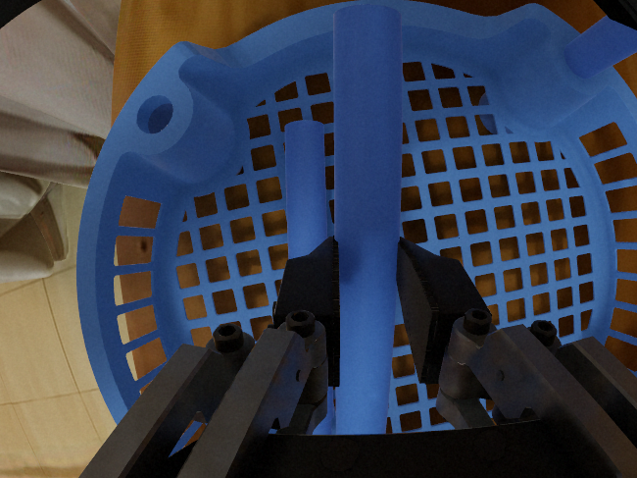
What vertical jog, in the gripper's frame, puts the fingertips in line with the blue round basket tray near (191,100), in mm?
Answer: 52 millimetres up
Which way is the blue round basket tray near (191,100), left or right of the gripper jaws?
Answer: left
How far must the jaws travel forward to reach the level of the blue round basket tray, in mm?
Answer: 44 millimetres
